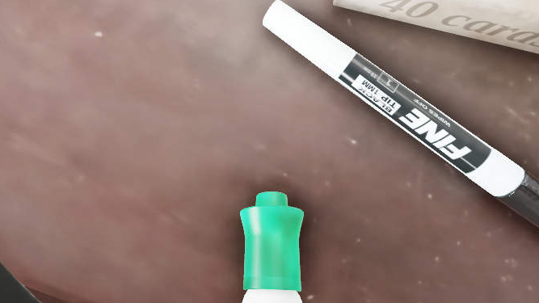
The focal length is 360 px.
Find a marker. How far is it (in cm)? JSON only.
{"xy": [427, 119], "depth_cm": 10.6}
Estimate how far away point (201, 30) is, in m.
0.119
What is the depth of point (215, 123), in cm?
11.7
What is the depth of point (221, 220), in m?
0.115
